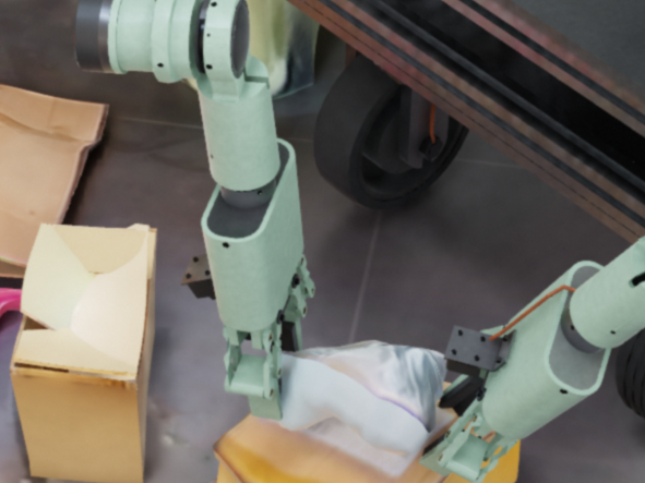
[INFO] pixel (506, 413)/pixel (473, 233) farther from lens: Pixel (473, 233).
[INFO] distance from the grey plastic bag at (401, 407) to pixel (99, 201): 0.53 m.
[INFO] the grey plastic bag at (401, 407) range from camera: 2.14 m.
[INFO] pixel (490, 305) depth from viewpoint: 2.51 m.
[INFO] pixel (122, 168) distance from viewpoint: 2.62 m.
